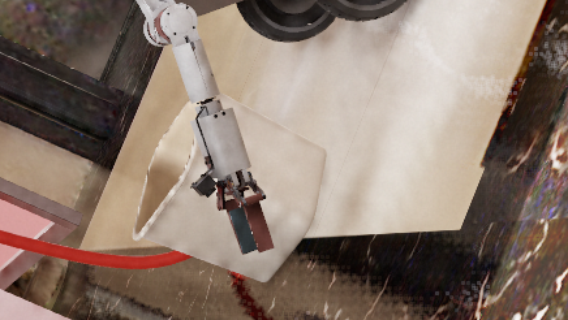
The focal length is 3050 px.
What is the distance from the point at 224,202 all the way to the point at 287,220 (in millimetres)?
307

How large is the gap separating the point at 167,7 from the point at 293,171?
1.456 ft

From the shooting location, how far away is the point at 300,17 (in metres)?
4.599

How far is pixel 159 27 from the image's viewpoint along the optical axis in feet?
12.955

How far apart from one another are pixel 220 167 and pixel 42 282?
1940 millimetres

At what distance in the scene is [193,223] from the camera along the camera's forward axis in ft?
14.083

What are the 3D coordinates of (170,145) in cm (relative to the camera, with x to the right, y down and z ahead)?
(-16.6, -2.2, 445.1)

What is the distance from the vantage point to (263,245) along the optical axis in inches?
153.74

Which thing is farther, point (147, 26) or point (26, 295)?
point (26, 295)

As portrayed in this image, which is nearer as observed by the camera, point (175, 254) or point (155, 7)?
point (155, 7)

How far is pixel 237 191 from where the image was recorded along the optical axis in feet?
12.771

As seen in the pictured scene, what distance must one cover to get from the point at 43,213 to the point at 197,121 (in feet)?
3.005

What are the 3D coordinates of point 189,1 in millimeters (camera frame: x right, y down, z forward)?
(-139, -233, 4492)

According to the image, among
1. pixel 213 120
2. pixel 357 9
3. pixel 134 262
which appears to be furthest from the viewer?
pixel 134 262

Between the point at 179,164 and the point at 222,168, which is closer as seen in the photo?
the point at 222,168

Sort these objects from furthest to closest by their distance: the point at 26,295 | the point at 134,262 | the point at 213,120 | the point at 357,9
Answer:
the point at 26,295 → the point at 134,262 → the point at 357,9 → the point at 213,120

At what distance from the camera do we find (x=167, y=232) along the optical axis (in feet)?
14.150

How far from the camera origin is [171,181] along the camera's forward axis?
4.446 metres

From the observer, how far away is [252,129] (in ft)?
14.167

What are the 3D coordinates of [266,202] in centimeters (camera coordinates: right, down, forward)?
(-2.5, 5.9, 426.3)

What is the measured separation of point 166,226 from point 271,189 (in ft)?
0.532

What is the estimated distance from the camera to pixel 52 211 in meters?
4.781

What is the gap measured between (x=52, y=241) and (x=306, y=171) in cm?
70.0
